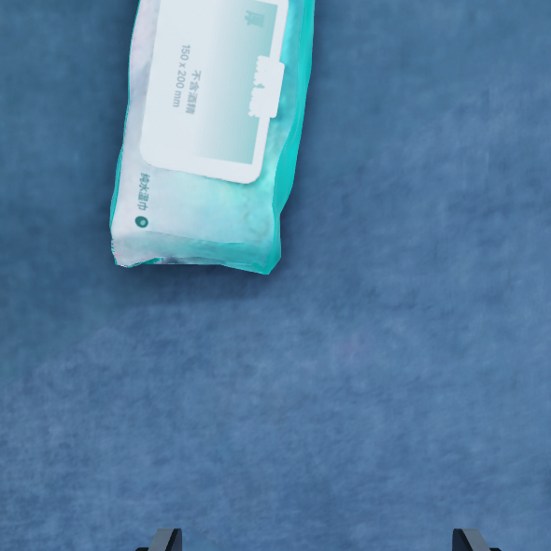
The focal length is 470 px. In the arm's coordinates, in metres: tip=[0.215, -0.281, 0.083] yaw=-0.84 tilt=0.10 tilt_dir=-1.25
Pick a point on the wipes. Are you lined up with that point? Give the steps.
Wipes: pixel (222, 19)
Where the gripper would land: (284, 364)
Gap right in the image: about -0.034 m
Gap up in the image: about 0.203 m
Image right, in the arm's axes = (cos(yaw), sin(yaw)) = (cos(-0.84), sin(-0.84)) = (0.667, -0.745)
Image up, in the arm's axes = (-sin(yaw), cos(yaw)) = (0.745, 0.667)
Move = gap right * image right + gap up * image up = -0.034 * (0.667, -0.745) + 0.203 * (0.745, 0.667) = (0.129, 0.161) m
Target = tip + move = (0.215, -0.281) + (0.129, 0.161) = (0.344, -0.120) m
Distance to move = sqrt(0.129^2 + 0.161^2) = 0.206 m
Lined up (within 0.02 m)? 0.206 >= 0.02, so no
